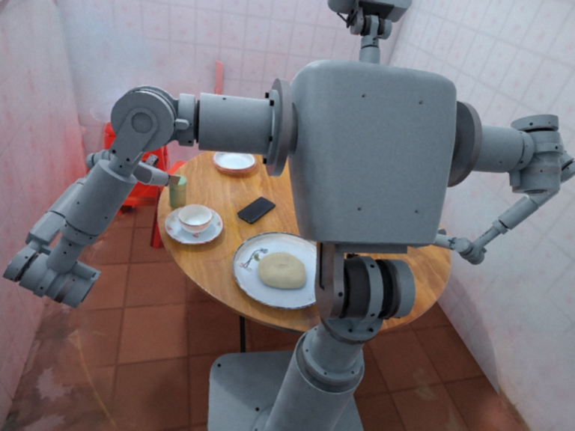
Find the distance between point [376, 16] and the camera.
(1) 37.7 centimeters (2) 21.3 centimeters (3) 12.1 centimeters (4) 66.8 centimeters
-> 4
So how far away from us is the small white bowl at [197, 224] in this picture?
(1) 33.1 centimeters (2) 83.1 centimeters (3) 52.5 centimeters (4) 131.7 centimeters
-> 4
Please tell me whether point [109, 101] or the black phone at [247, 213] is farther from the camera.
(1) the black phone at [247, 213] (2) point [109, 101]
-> 2
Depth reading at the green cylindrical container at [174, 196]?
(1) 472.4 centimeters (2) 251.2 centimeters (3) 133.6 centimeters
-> 3
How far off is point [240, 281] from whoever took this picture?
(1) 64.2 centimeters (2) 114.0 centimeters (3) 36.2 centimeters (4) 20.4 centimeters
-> 2
